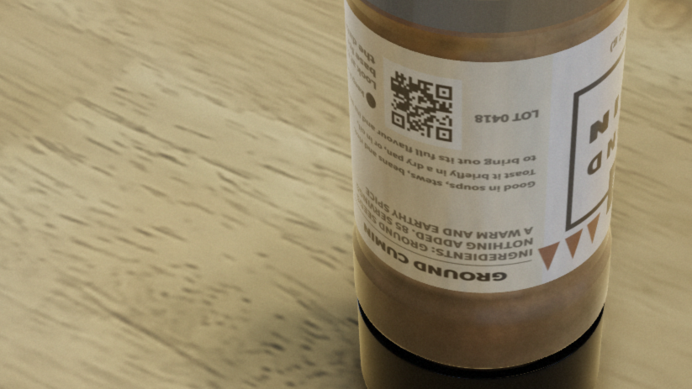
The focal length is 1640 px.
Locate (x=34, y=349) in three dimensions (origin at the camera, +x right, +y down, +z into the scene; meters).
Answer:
(-0.060, 0.030, 0.316)

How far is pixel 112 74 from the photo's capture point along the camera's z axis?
38.6cm

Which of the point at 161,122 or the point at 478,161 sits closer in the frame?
the point at 478,161

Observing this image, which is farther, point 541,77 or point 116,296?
point 116,296

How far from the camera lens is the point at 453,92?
241 millimetres

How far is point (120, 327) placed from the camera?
1.049 feet

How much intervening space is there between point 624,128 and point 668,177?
19mm

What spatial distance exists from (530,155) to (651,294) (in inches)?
3.25

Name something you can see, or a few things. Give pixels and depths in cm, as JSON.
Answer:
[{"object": "spice bottle", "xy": [510, 160], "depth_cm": 24.8}]

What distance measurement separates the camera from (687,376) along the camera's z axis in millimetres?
302

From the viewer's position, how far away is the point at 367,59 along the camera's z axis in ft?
0.81

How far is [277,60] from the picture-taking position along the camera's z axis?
0.39m

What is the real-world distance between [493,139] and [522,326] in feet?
0.13

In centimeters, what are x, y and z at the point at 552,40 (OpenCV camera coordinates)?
(3.0, -2.2, 23.5)

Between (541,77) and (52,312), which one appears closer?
(541,77)

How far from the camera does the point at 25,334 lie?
319mm

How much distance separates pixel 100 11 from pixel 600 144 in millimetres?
185

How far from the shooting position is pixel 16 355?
1.033 ft
